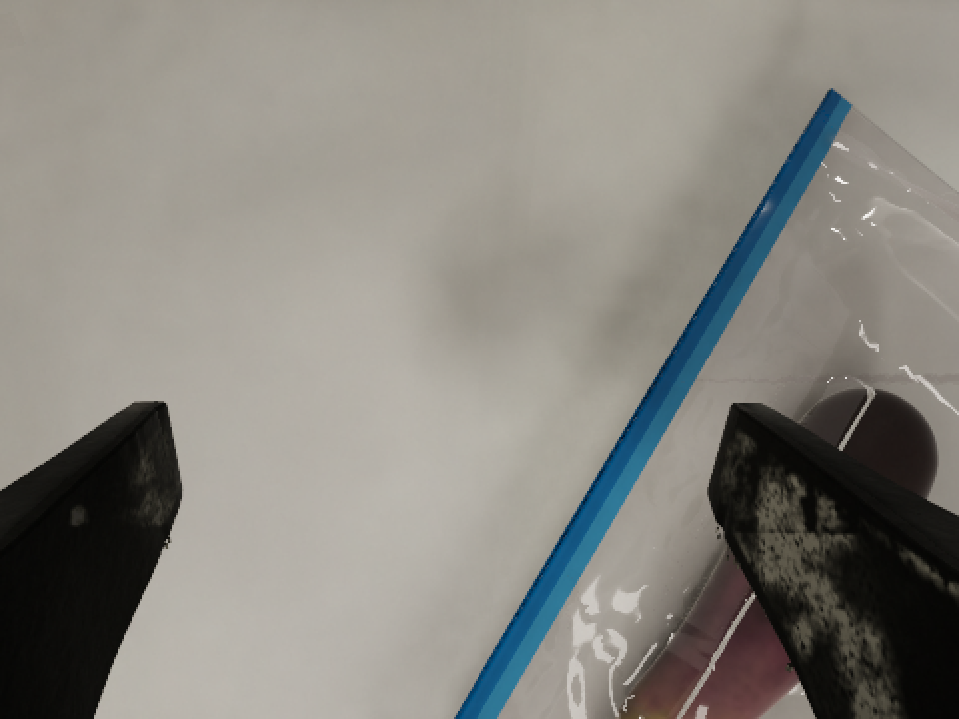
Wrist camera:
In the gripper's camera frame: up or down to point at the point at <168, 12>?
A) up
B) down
A
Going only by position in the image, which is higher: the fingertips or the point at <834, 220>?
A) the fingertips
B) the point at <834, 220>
B
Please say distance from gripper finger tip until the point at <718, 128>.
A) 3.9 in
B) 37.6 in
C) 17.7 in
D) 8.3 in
D
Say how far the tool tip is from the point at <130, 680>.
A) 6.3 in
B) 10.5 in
A
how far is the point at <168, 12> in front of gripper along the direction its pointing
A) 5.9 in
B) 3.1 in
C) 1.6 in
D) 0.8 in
A
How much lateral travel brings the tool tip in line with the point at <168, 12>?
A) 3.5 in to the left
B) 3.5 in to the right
A
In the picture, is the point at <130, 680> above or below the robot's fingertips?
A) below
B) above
A
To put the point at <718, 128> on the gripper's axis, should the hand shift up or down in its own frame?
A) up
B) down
A
